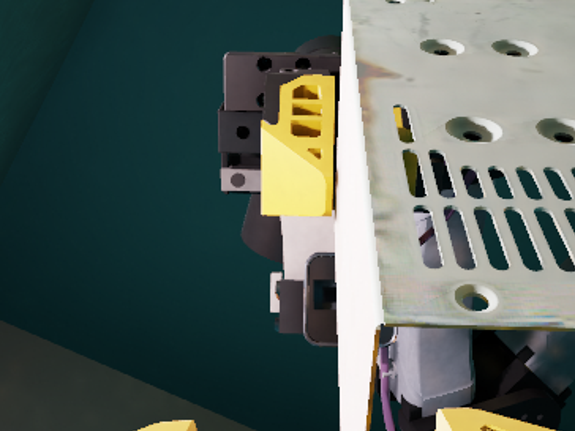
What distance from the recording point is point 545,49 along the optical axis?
0.556 ft

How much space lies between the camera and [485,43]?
6.81 inches

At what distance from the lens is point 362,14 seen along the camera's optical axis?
0.190 meters

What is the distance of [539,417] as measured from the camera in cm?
50.9

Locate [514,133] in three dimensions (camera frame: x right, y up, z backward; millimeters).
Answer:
(45, 16, -135)

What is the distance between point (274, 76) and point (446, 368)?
0.290 m

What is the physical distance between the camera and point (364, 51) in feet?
0.554

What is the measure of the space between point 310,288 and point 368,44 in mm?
154

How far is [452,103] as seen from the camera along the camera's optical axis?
0.478ft

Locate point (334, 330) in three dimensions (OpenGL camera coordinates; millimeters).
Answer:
(21, -51, -305)

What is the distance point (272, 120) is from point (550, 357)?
1.181 feet

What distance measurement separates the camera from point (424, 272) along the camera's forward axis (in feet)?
0.332

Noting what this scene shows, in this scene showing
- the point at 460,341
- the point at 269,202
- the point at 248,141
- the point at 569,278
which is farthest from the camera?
the point at 460,341

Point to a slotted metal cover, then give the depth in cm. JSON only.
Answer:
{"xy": [498, 87], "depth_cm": 15.2}

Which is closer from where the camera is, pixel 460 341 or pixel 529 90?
pixel 529 90

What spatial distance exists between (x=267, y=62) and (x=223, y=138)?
38 millimetres

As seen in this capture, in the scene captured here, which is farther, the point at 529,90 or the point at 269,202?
the point at 269,202

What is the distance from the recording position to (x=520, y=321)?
9.3 centimetres
